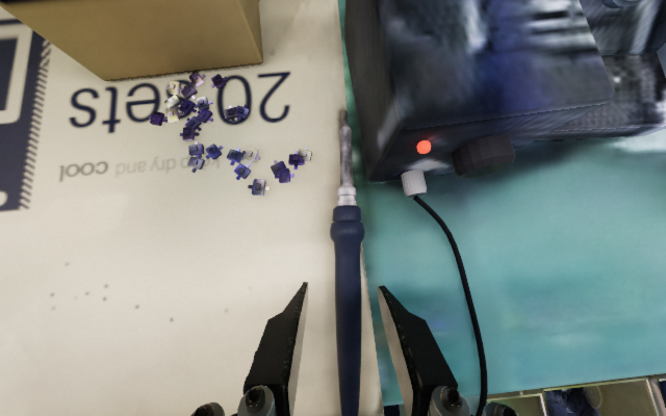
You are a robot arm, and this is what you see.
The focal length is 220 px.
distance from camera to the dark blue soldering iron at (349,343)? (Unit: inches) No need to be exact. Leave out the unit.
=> 5
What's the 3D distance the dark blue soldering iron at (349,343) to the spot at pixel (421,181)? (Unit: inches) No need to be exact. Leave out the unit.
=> 4
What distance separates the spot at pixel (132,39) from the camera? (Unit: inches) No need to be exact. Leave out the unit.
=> 5
